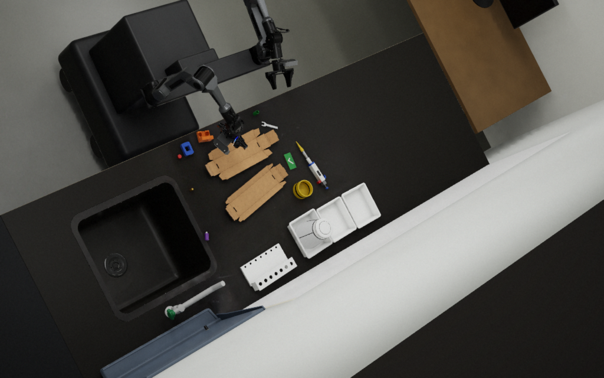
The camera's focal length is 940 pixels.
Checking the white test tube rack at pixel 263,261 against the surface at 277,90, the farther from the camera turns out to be the surface at 277,90.
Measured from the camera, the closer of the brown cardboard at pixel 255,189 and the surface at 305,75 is the brown cardboard at pixel 255,189.
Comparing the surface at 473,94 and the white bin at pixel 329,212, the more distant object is the surface at 473,94.
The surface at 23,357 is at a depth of 3.7 m.
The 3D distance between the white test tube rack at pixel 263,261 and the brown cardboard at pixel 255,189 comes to 0.3 m.
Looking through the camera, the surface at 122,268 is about 4.3 m away.
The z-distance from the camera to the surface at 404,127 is 5.0 m.
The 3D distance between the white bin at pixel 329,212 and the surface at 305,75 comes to 1.5 m.
